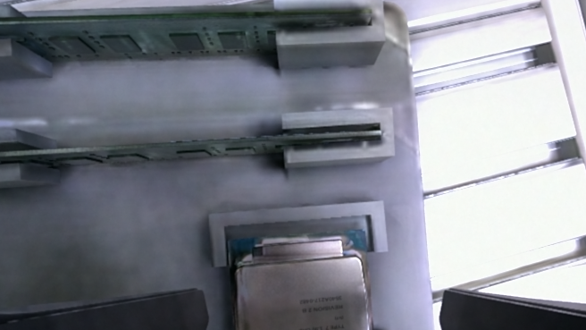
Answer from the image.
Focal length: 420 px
A string stretched from the spot at pixel [272, 91] to the ram stick located at [127, 154] would measure 2 inches.
Looking through the camera, the silver cpu located at [276, 312] is about 5 inches away.
From the camera's viewpoint, the farther of the ram stick located at [127, 154] and the spot at pixel [367, 101] is the spot at pixel [367, 101].
